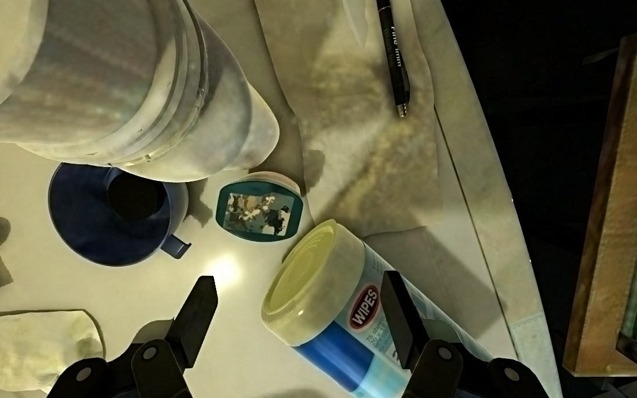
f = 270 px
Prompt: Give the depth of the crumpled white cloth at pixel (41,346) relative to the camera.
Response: 25.9 cm from the camera.

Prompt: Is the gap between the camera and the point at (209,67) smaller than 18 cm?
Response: yes

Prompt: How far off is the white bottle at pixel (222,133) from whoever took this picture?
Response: 10.8 cm, roughly.

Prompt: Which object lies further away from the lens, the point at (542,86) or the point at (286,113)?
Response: Looks like the point at (542,86).

